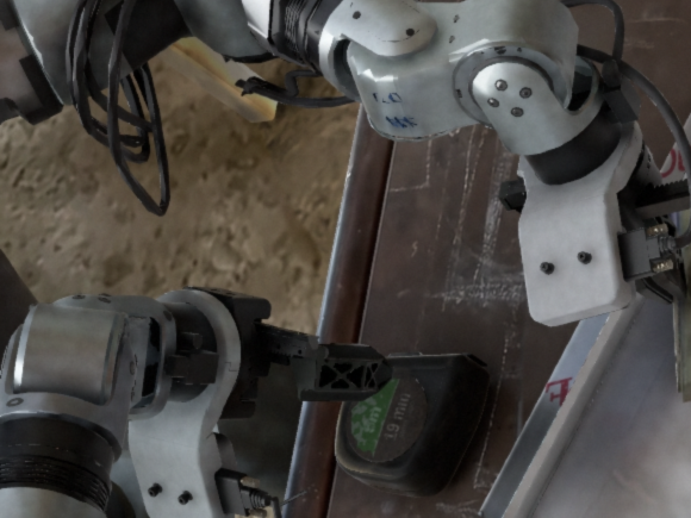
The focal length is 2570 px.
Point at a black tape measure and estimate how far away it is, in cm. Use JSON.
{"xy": [437, 428], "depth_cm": 140.1}
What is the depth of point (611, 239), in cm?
120.7
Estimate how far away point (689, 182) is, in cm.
120.3
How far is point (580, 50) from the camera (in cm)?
123.5
